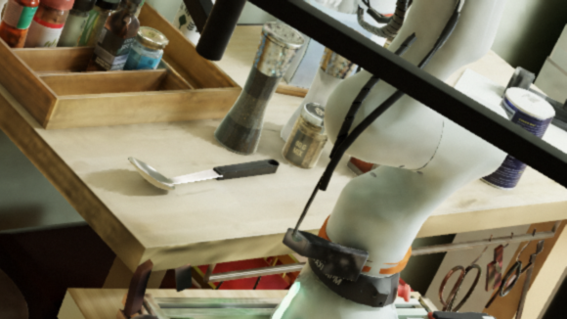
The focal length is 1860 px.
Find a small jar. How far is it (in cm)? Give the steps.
Pixel: (300, 139)
Edge pixels: (289, 135), (321, 151)
Span in pixels = sqrt((321 - 289)**2 + (151 - 135)**2) = 36 px
Real span ~ 5.3 cm
Distance = focal length * real span / span in pixels = 1860 * 5.3 / 36 = 273.8 cm
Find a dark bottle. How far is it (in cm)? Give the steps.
Pixel: (112, 40)
Edge pixels: (101, 33), (132, 45)
Span in pixels = sqrt((132 - 101)**2 + (45 - 33)**2) = 33 px
Real span ~ 5.1 cm
Distance = focal length * real span / span in pixels = 1860 * 5.1 / 33 = 287.5 cm
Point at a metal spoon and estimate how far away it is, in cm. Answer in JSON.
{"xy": [145, 171], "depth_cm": 253.0}
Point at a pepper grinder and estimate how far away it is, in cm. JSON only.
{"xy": [232, 133], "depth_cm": 269.7}
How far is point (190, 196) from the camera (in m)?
2.54
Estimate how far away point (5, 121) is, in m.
2.58
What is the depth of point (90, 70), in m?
2.71
